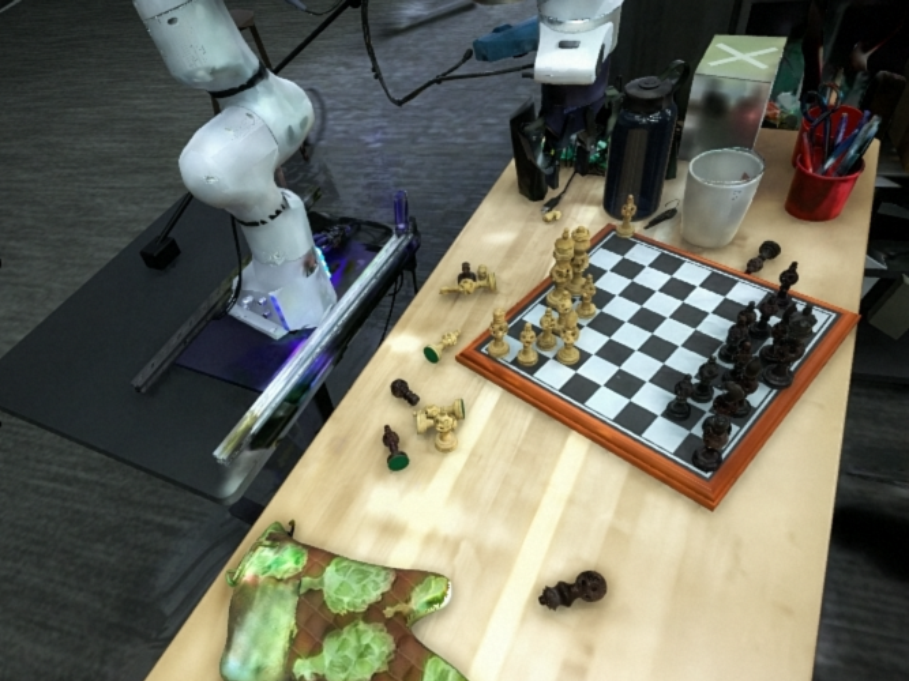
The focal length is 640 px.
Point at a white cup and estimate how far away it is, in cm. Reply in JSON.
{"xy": [724, 194], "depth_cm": 89.8}
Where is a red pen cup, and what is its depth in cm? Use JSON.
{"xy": [829, 194], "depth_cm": 94.7}
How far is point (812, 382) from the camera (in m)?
0.80
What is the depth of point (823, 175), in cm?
97.2
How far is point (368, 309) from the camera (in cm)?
123.2
